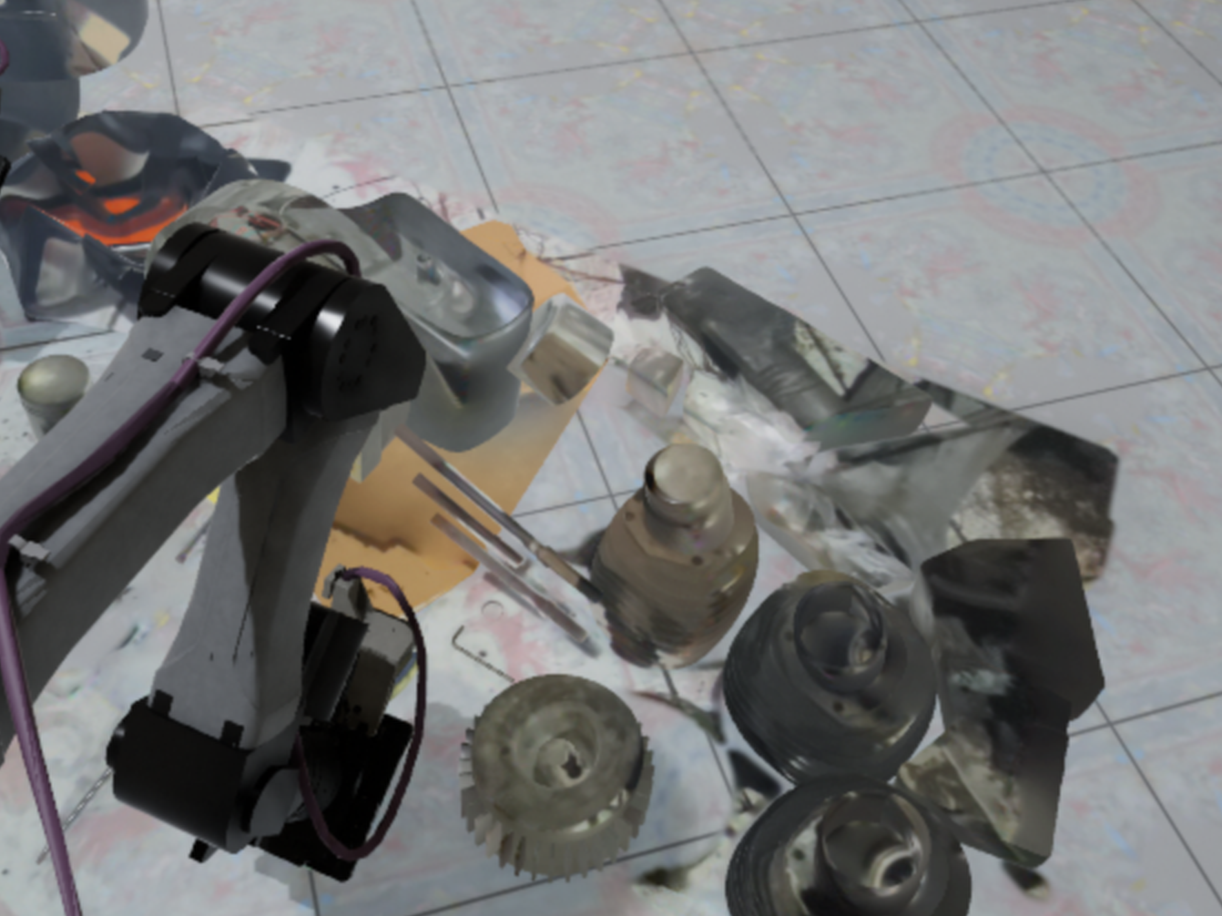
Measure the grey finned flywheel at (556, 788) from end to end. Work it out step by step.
Physical size ≈ 13.1 cm
Endpoints: (556, 674), (556, 876)
Size in the image = 876 - 674 = 202 px
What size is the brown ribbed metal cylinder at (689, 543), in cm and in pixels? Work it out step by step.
Physical size ≈ 15.3 cm
Endpoints: (623, 650), (729, 481)
Size in the image = sqrt((729 - 623)^2 + (650 - 481)^2) = 199 px
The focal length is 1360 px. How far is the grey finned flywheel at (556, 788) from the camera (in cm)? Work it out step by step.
Distance = focal length * physical size / size in the image = 1360 * 13.1 / 202 = 88.2 cm
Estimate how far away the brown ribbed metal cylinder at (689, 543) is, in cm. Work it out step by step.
Distance = focal length * physical size / size in the image = 1360 * 15.3 / 199 = 104.6 cm
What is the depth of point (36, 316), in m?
1.238
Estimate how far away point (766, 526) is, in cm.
110.7
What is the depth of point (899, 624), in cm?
99.1
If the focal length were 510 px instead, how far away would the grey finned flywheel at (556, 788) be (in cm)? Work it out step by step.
Distance = focal length * physical size / size in the image = 510 * 13.1 / 202 = 33.1 cm
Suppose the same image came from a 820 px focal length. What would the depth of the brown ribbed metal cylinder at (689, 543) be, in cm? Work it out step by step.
Distance = focal length * physical size / size in the image = 820 * 15.3 / 199 = 63.0 cm
